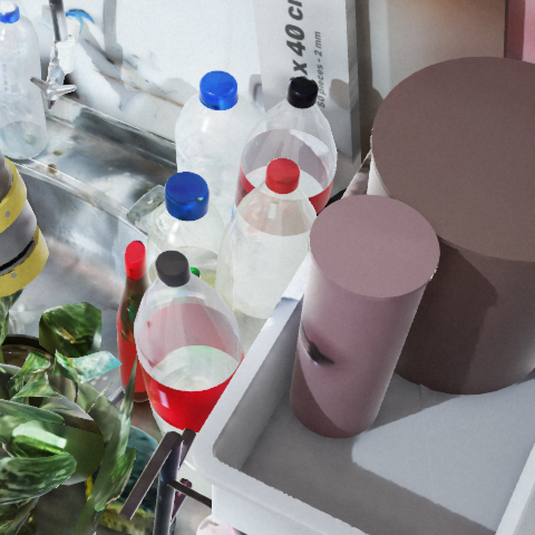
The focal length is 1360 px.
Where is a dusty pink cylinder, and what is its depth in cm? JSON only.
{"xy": [351, 336], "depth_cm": 113.0}
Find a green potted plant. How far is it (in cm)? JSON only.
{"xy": [0, 391], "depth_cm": 130.2}
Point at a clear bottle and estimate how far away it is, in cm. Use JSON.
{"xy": [13, 138], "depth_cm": 168.8}
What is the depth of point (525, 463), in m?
1.265
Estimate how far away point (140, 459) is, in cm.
144.8
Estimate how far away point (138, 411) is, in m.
1.510
